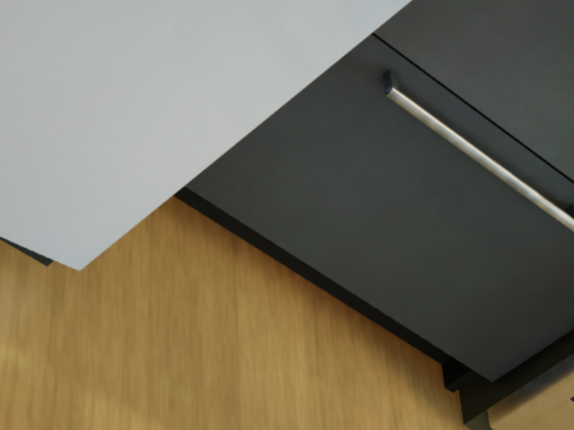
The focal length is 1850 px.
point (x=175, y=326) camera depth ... 2.17 m
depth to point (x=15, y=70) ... 1.77 m
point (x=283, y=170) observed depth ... 2.21 m
